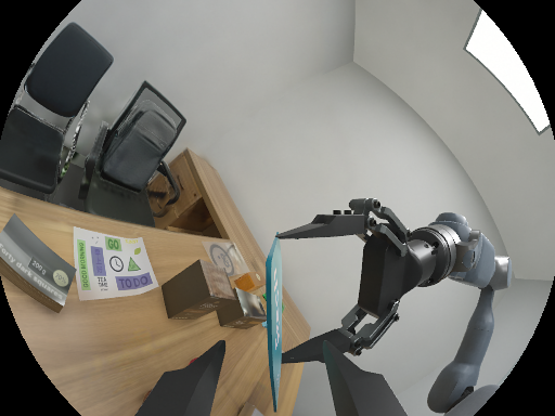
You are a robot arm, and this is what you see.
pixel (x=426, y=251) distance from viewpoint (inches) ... 6.0
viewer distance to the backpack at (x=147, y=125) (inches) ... 29.8
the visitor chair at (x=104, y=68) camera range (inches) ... 20.1
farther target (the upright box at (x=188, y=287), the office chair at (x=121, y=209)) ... office chair
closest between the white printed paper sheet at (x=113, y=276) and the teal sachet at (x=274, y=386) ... teal sachet
